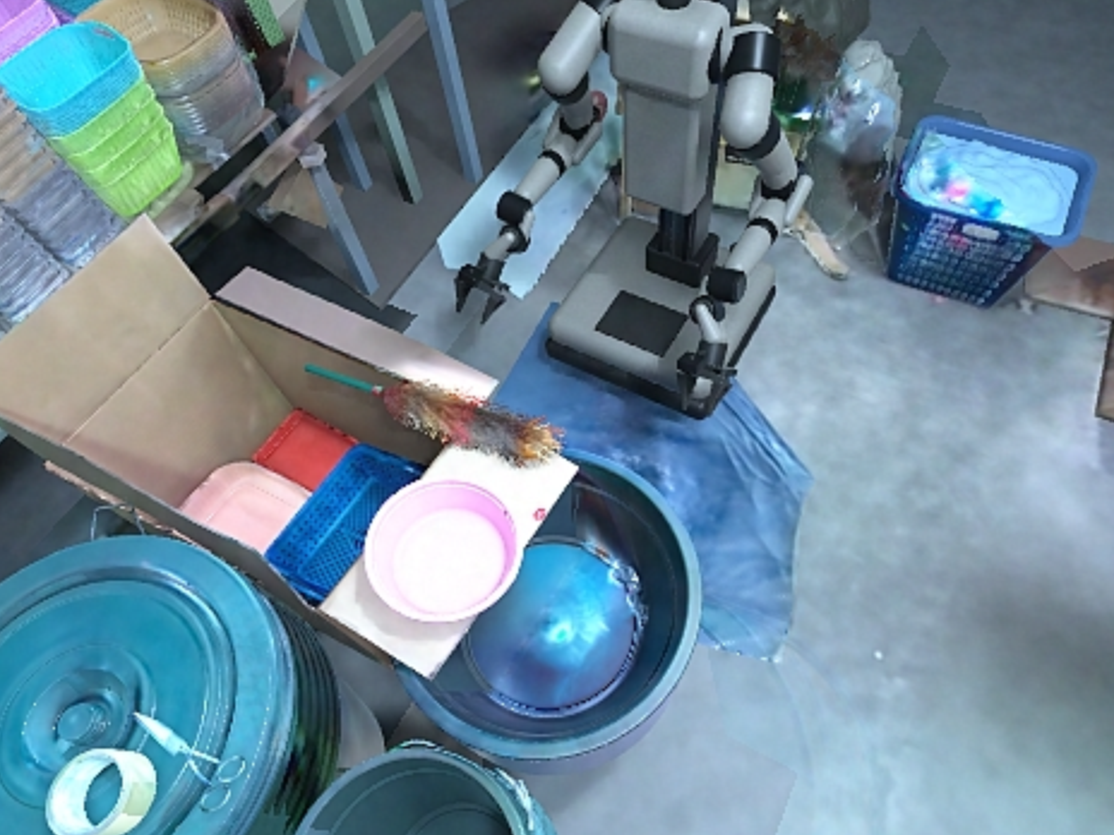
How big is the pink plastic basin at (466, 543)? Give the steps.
True size ≈ 24.7 cm
Edge pixels: (364, 549), (522, 549)
Size in the image = 522 - 364 = 158 px
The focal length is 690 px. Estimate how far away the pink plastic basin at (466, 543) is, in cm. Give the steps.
Depth = focal length × true size / size in the image = 690 × 24.7 / 158 = 107.9 cm
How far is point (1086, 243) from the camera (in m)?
2.07
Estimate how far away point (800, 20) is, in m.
1.89
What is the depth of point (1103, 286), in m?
1.99
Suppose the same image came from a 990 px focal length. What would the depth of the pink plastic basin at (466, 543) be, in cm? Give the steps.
Depth = focal length × true size / size in the image = 990 × 24.7 / 158 = 154.8 cm
